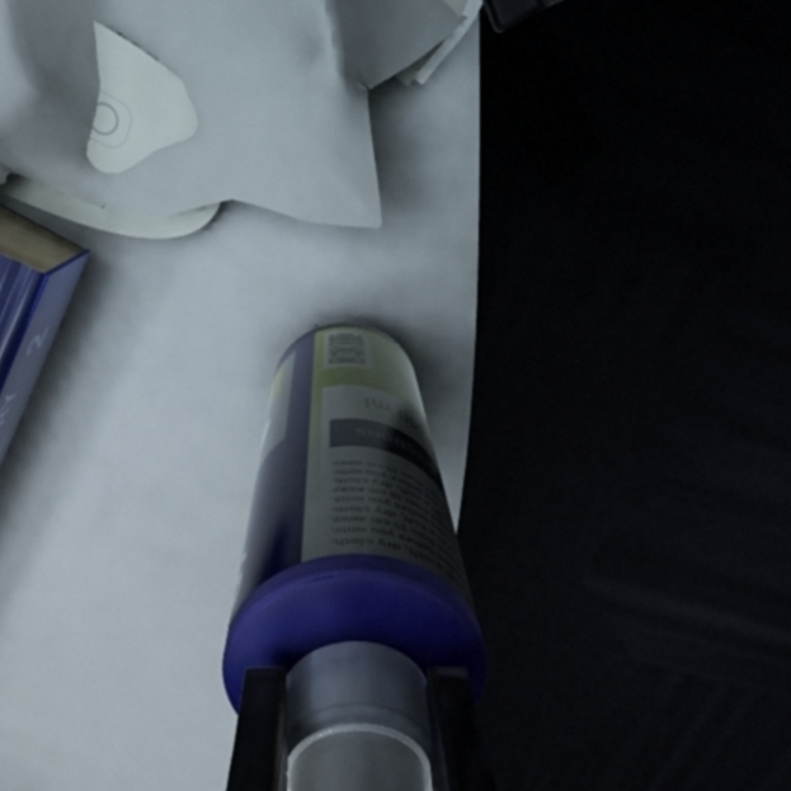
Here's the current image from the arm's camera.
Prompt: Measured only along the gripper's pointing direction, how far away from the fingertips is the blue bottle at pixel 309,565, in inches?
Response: 0.4 in.

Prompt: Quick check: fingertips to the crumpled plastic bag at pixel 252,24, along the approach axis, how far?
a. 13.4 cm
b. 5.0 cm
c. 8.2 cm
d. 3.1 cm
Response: a

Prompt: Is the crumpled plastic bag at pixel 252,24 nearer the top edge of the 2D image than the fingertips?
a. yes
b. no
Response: a

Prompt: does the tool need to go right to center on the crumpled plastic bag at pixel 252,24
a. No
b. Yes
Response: a

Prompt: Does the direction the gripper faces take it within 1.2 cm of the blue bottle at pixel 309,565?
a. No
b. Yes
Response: a

